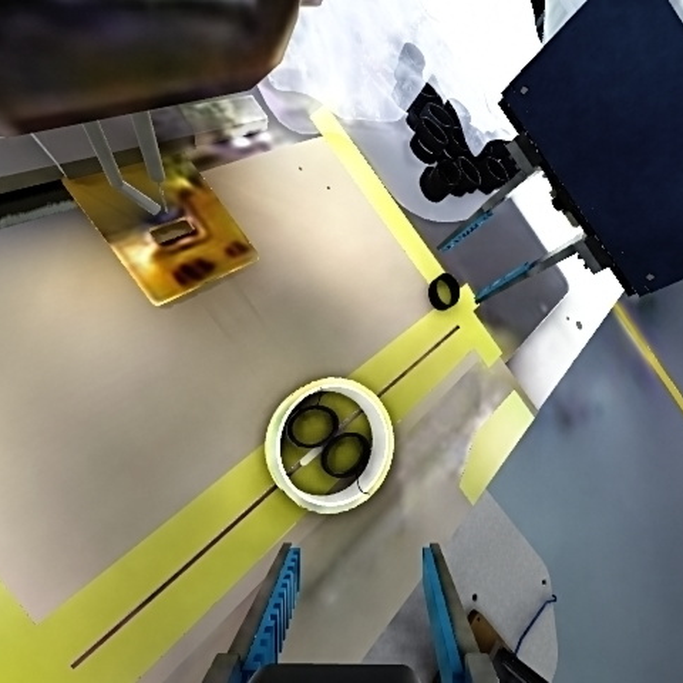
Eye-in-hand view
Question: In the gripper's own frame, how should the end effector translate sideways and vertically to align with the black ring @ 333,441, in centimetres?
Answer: Move 2.3 centimetres left and 1.8 centimetres up.

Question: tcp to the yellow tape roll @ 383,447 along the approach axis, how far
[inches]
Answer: Around 4.0 inches forward.

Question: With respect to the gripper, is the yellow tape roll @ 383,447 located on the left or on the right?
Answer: Looks like right.

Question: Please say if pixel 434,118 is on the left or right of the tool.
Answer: Right.

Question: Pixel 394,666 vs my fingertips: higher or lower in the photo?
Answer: Pixel 394,666 is lower in the photo.

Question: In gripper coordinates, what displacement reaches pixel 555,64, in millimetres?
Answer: Move 110 millimetres right, 248 millimetres up and 59 millimetres forward.

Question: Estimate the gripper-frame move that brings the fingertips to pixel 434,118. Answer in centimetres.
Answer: Using the gripper's own axes, the move from the fingertips to pixel 434,118 is 7.0 centimetres right, 32.5 centimetres up and 21.7 centimetres forward.

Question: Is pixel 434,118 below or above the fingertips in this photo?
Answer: In the photo, pixel 434,118 is above the fingertips.

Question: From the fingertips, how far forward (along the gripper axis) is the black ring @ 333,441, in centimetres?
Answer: About 9.6 centimetres, forward only.

